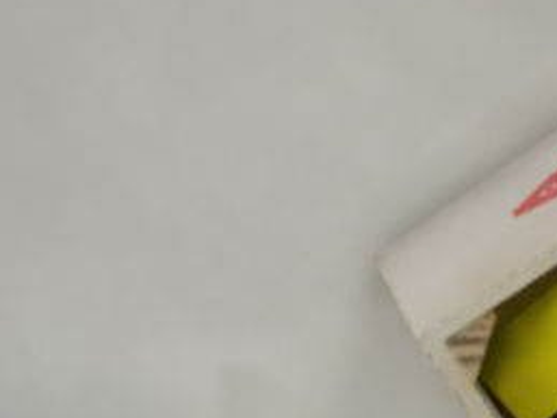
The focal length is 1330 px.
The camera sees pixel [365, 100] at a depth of 353 millimeters.
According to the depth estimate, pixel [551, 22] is 352 millimeters from the camera.
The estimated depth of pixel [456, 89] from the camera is 354 millimeters.
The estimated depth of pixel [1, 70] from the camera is 341 millimeters.
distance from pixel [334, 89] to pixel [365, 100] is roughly 9 millimeters
